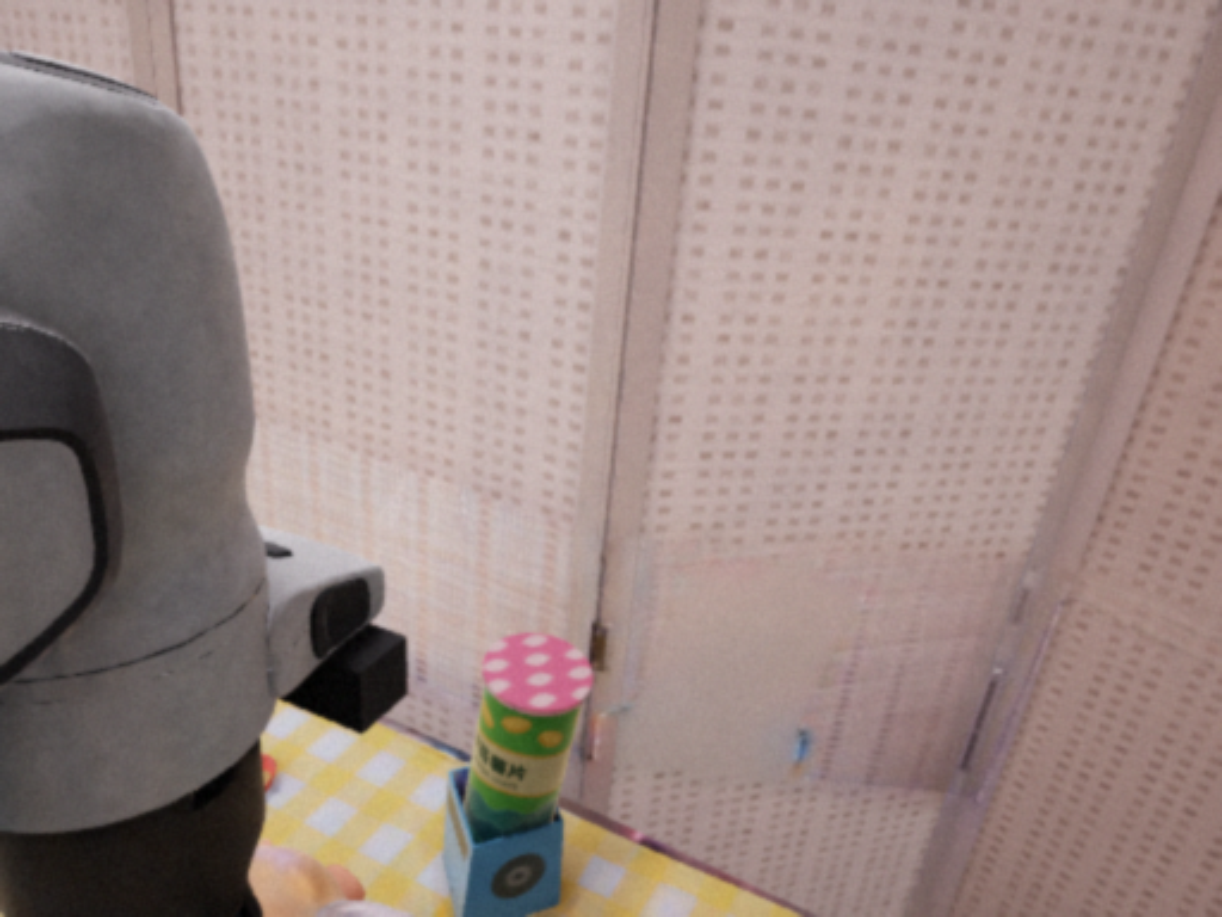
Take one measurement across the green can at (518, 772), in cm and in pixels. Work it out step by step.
True size ~ 6.3 cm
Edge pixels: (470, 763), (563, 781)
Apparent size = sqrt((563 - 470)**2 + (781 - 763)**2) = 95 px
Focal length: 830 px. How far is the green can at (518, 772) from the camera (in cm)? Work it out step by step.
Depth = focal length * true size / apparent size = 830 * 6.3 / 95 = 55.0 cm
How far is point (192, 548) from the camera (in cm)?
20.7
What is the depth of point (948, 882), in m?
1.04
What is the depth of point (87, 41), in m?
0.80
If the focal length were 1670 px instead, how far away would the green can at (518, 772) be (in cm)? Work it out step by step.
Depth = focal length * true size / apparent size = 1670 * 6.3 / 95 = 110.7 cm
